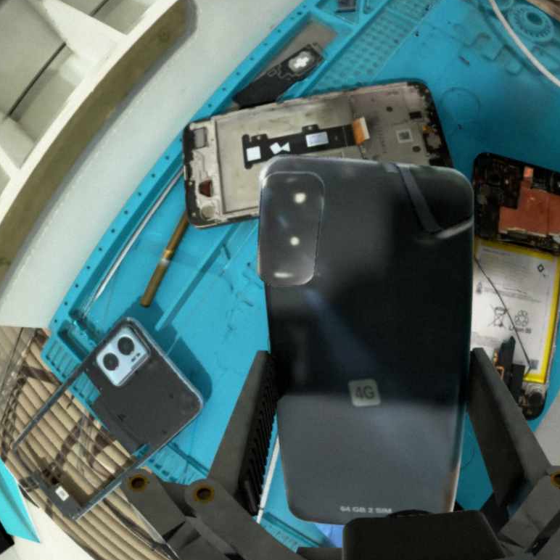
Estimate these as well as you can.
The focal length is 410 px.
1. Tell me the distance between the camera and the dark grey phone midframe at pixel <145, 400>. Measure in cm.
I'd estimate 23.4 centimeters.
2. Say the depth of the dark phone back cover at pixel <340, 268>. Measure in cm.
The depth is 14.5 centimeters.
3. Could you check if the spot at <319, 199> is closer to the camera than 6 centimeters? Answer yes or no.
no
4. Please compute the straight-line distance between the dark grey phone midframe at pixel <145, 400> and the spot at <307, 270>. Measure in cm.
It's about 14.9 centimeters.
